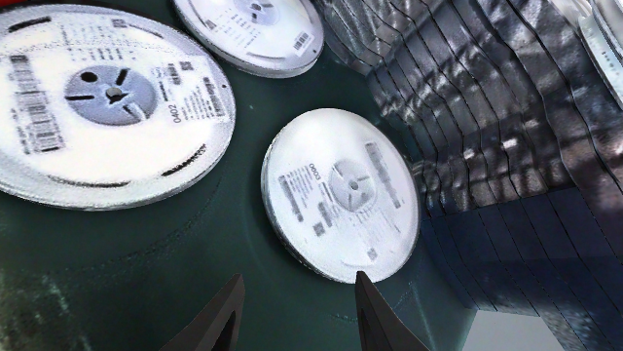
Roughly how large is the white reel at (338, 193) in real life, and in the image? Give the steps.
True span ≈ 17.2 cm
Opposite edges: (279, 134), (406, 261)
Apparent span = √((406 - 279)² + (261 - 134)²) = 180 px
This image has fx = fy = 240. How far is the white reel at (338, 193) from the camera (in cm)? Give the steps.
Distance = focal length × true span / apparent span = 240 × 17.2 / 180 = 22.9 cm
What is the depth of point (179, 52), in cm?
21.7
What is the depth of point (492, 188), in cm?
21.8
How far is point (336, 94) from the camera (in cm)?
30.6
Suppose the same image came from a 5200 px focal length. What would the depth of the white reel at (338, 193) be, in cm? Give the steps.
Distance = focal length × true span / apparent span = 5200 × 17.2 / 180 = 496.9 cm
